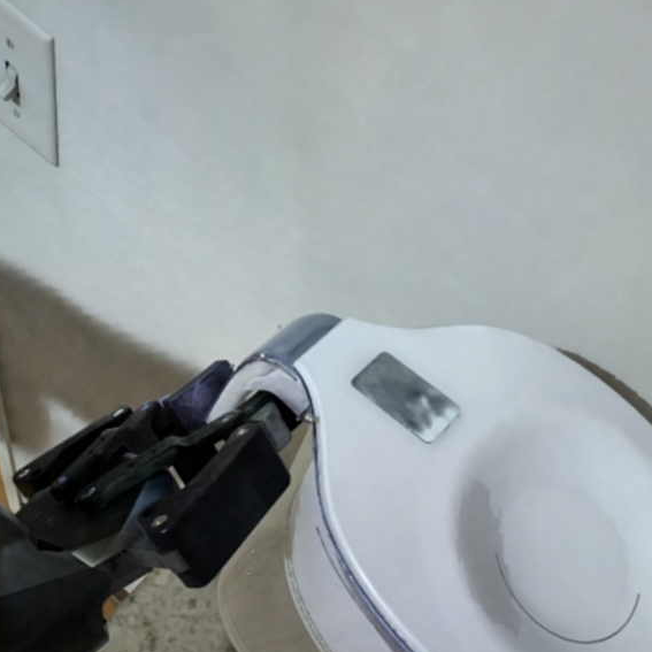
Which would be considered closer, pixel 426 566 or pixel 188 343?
pixel 426 566

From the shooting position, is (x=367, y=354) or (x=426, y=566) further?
(x=367, y=354)

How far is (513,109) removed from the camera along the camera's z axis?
330mm

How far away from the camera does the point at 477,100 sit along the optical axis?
338 mm

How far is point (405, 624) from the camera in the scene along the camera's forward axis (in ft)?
0.689

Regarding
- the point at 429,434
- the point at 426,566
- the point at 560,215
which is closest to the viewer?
the point at 426,566

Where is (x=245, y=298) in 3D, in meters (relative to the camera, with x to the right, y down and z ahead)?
(-0.058, -0.019, 0.547)

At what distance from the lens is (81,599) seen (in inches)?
9.58

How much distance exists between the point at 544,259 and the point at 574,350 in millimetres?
57

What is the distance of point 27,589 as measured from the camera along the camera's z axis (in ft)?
0.773

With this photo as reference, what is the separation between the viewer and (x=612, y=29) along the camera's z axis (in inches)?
11.23

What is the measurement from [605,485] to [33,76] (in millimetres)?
463

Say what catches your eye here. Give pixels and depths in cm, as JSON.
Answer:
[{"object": "water filter pitcher", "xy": [452, 532], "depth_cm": 23.0}]

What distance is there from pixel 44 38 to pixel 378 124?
9.87 inches

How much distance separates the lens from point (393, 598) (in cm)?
21.4

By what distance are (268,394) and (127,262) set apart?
1.172ft

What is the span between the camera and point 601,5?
28.3 centimetres

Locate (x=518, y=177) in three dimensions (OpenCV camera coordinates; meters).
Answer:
(0.092, -0.070, 0.347)
